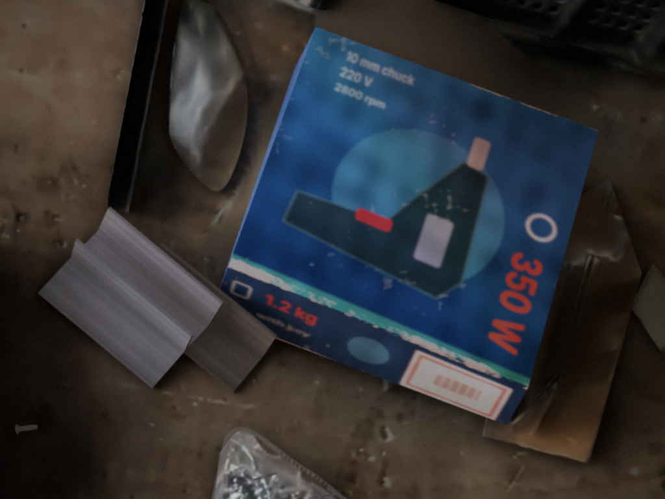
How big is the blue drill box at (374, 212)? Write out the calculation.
Real size ≈ 20.3 cm
Edges: (259, 170), (557, 279)
Apparent size = √((557 − 259)² + (279 − 170)²) = 317 px
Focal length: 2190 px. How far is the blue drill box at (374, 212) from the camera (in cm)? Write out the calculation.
Distance = focal length × real size ÷ apparent size = 2190 × 20.3 ÷ 317 = 140.2 cm
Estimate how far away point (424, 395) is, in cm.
140.5
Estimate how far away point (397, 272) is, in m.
1.38
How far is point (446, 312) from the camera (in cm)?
137.0
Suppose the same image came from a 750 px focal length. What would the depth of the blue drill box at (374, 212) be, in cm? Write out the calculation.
Distance = focal length × real size ÷ apparent size = 750 × 20.3 ÷ 317 = 48.0 cm
